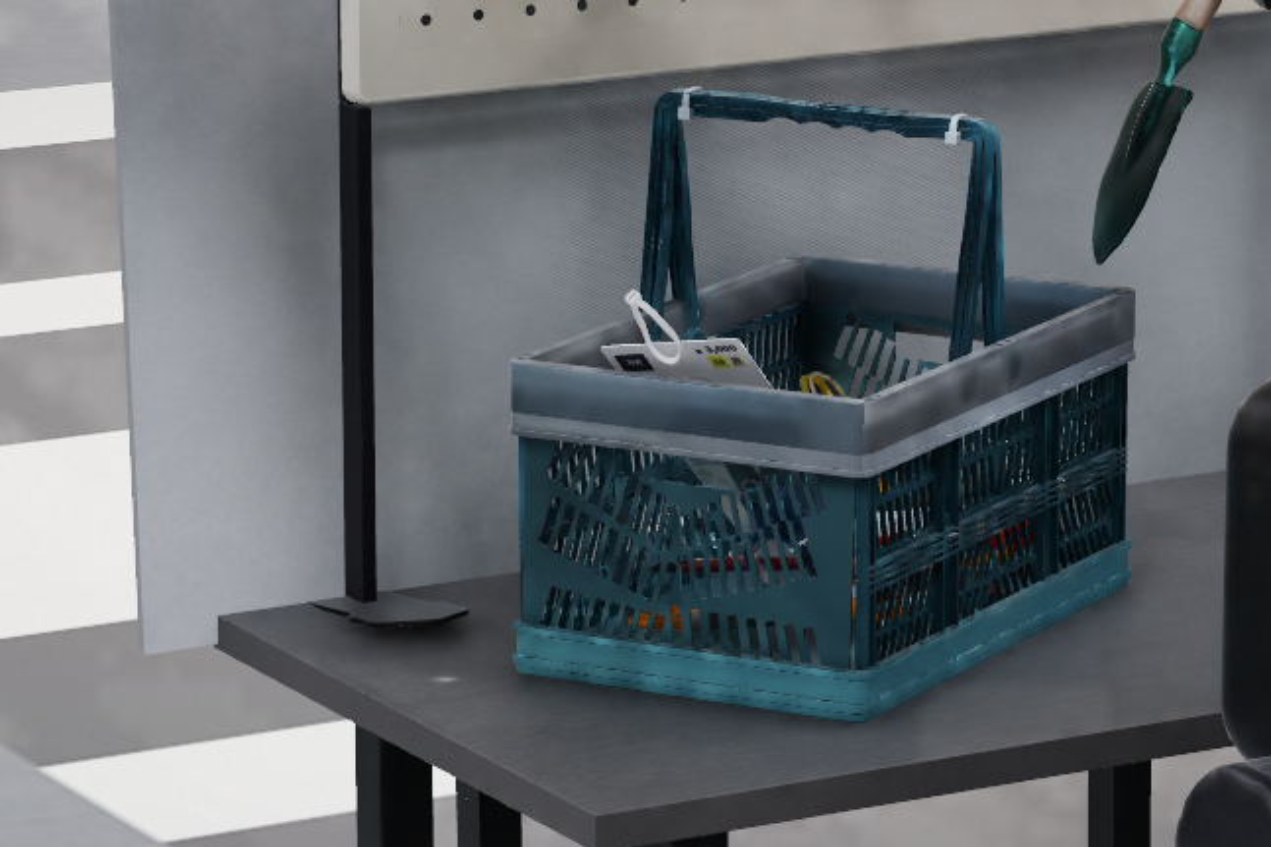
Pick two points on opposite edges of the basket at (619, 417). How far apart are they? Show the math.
Real span ≈ 30.4 cm
Edge pixels: (795, 713), (858, 106)
Span in the image = √((858 - 795)² + (713 - 106)²) = 610 px
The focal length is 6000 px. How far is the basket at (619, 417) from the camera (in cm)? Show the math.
Distance from the camera = focal length × real span / span in the image = 6000 × 30.4 / 610 = 299.0 cm
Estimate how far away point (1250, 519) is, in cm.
260.7
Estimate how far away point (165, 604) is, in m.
2.994
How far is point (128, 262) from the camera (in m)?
2.943
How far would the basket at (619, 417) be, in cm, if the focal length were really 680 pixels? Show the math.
Distance from the camera = focal length × real span / span in the image = 680 × 30.4 / 610 = 33.9 cm
